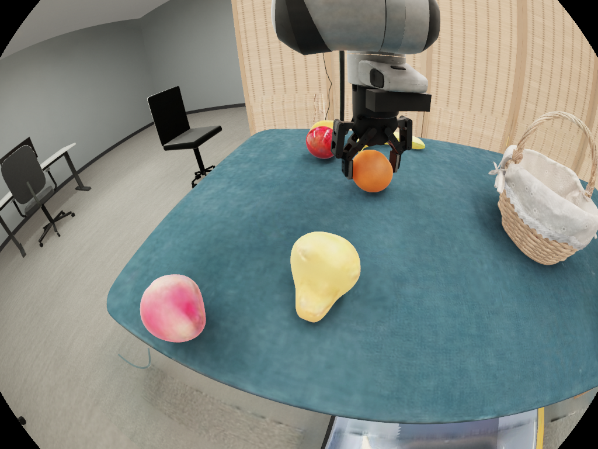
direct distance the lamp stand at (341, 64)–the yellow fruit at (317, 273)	32.4 inches
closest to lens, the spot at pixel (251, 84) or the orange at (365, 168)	the orange at (365, 168)
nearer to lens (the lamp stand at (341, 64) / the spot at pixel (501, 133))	the lamp stand at (341, 64)
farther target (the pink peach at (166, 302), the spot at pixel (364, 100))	the spot at pixel (364, 100)
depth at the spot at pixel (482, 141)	36.6 inches
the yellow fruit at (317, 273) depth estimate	8.7 inches
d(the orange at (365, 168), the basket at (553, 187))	16.4 inches
